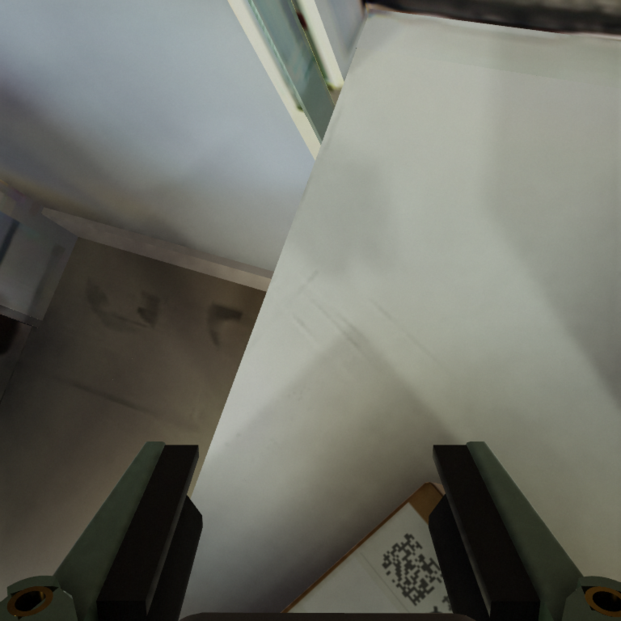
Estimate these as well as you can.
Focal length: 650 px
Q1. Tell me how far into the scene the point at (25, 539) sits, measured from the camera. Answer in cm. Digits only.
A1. 109

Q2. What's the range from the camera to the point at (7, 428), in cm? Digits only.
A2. 115

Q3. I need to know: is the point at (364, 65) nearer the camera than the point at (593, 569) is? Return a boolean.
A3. false

